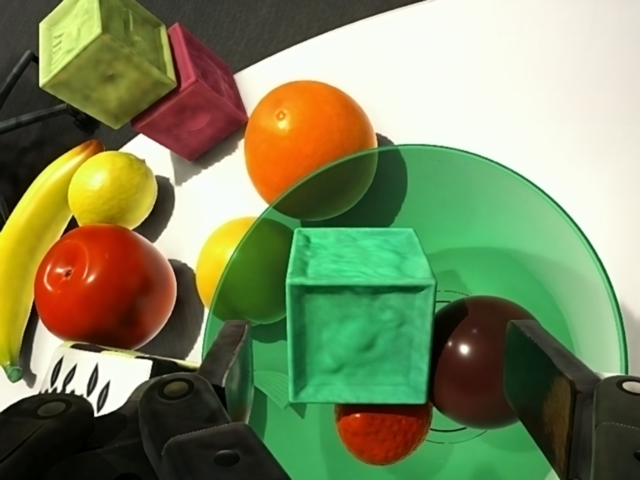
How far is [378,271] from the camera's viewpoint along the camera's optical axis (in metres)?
0.20

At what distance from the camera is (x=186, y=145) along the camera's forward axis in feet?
1.20

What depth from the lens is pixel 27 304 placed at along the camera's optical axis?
0.41 m

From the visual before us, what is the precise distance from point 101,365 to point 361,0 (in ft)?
4.26

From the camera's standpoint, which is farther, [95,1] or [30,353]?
[30,353]

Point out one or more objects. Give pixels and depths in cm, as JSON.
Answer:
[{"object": "green block", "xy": [362, 358], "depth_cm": 20.2}, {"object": "yellow-green block", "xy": [95, 67], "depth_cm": 30.0}, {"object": "yellow lemon", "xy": [95, 192], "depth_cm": 33.9}, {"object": "red fruit", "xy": [94, 279], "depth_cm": 28.4}]

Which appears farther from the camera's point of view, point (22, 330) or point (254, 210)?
point (22, 330)

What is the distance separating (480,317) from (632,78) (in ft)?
0.47

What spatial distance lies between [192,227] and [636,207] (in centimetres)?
25.6

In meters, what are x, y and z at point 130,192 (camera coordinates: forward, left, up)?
(0.347, 0.123, 0.031)

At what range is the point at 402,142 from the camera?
30.0 cm

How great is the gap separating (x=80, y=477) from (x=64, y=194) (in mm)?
359

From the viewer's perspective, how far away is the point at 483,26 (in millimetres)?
295

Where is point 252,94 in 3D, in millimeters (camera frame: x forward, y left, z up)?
(368, 47, 100)

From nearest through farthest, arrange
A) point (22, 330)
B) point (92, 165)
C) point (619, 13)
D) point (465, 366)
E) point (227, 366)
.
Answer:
point (227, 366) → point (465, 366) → point (619, 13) → point (92, 165) → point (22, 330)

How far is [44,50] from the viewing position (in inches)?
12.25

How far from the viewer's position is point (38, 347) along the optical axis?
401 millimetres

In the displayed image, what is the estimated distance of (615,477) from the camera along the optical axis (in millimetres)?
61
